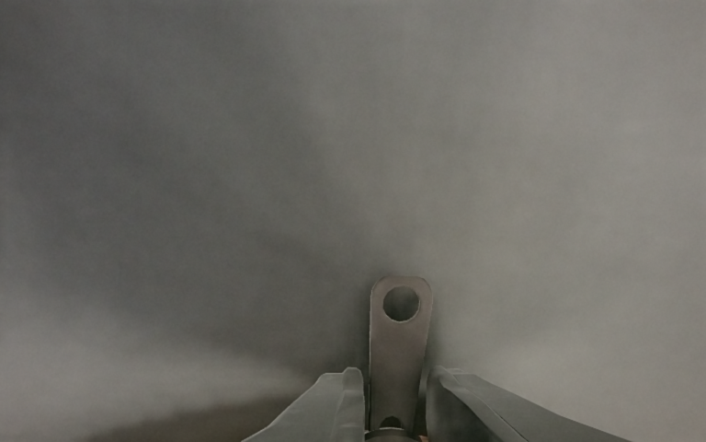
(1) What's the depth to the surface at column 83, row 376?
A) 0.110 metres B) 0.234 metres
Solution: A)
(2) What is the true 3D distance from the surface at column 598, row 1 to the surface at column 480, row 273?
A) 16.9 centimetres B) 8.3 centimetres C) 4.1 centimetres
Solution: C)
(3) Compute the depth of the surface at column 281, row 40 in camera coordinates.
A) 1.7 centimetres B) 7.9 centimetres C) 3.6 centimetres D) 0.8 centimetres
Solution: B)
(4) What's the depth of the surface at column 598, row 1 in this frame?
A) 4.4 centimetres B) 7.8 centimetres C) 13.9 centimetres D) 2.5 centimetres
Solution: B)
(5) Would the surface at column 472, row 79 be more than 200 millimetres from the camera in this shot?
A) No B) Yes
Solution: A)
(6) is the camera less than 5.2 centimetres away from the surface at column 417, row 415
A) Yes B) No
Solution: B)
